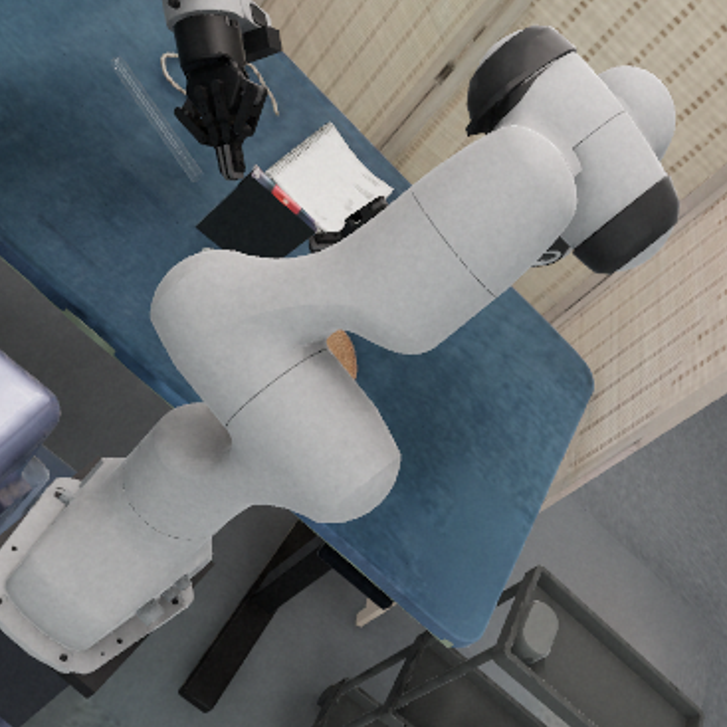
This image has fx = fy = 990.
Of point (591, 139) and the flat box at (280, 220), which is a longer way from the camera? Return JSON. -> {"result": "flat box at (280, 220)"}
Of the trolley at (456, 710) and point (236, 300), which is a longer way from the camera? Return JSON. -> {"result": "trolley at (456, 710)"}
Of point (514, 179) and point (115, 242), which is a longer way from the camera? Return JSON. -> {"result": "point (115, 242)"}
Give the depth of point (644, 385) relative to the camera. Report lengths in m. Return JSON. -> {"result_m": 1.66}
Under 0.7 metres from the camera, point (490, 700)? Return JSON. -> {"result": false}
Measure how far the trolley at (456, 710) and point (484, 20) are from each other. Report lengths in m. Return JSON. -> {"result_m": 1.19}
